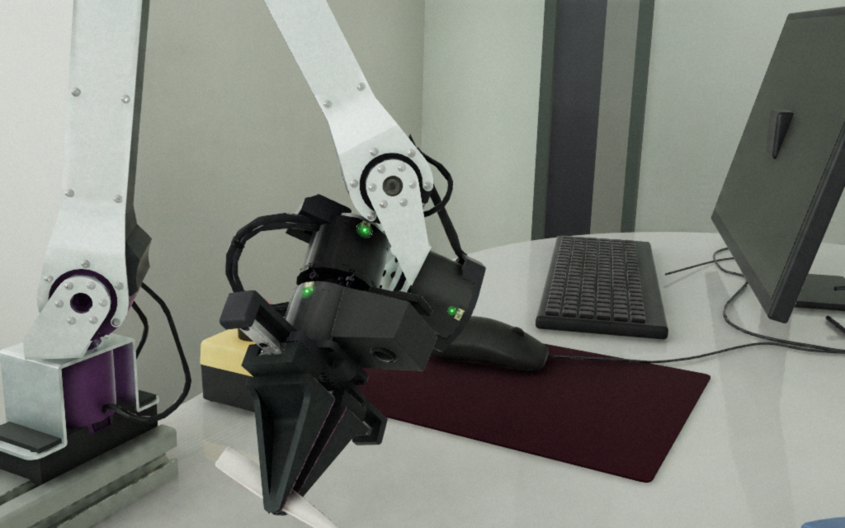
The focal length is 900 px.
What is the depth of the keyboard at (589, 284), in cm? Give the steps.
True size ≈ 14.7 cm
Opposite edges: (545, 281), (660, 291)
Size in pixels = √((660 - 545)² + (291 - 281)²) = 115 px
Depth = focal length × true size / size in pixels = 900 × 14.7 / 115 = 115.0 cm
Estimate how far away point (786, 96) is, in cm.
120.1
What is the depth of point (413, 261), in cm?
61.0
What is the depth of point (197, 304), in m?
2.182
